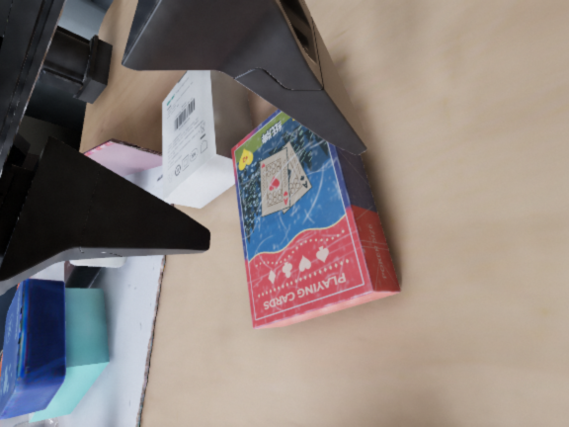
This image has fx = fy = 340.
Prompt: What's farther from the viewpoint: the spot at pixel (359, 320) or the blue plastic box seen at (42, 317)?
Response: The blue plastic box seen at (42, 317).

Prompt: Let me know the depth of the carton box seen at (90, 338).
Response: 28.3 centimeters.

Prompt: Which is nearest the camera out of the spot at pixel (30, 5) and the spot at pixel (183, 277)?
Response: The spot at pixel (30, 5).

